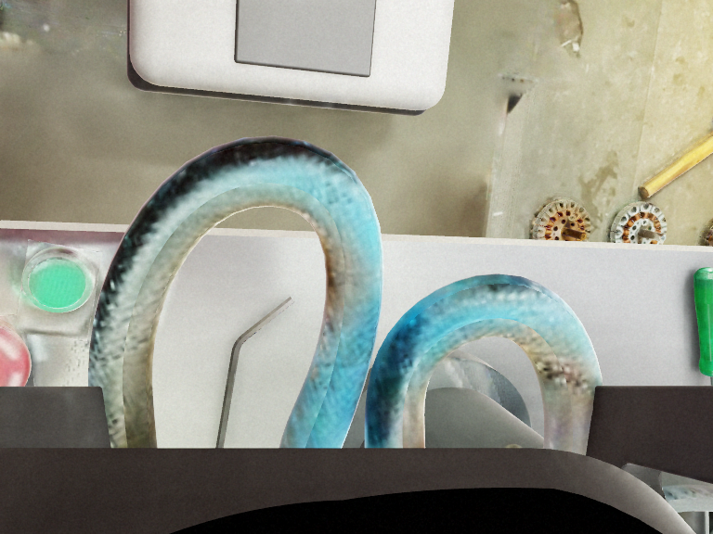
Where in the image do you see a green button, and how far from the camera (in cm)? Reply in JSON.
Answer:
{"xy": [61, 281], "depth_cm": 27.3}

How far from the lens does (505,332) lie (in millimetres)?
89

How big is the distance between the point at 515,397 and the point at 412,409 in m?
0.274

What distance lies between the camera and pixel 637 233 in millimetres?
1345

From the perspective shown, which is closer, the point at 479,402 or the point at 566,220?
the point at 479,402

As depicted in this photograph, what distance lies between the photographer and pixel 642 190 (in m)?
1.354

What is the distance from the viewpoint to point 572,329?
89mm

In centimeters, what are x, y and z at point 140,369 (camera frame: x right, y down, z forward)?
(-3.2, 1.5, 9.1)

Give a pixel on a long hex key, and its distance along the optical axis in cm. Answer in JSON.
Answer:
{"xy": [287, 303], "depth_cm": 31.5}

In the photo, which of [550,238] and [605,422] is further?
[550,238]

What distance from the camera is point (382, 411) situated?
9.2cm

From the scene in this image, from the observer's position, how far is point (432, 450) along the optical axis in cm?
1.8

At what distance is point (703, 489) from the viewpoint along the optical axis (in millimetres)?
189

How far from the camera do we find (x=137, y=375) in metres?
0.091

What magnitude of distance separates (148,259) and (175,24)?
842mm

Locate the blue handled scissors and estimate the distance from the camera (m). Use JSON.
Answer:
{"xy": [352, 304], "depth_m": 0.087}

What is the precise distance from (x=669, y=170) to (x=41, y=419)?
1.481 m

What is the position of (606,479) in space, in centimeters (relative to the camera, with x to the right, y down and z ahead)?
(0.7, 0.6, 1.7)

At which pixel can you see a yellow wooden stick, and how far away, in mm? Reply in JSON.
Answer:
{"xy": [707, 144], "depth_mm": 1360}

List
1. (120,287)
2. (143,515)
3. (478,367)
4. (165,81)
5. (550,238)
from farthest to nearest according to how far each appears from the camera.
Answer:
(550,238), (165,81), (478,367), (120,287), (143,515)
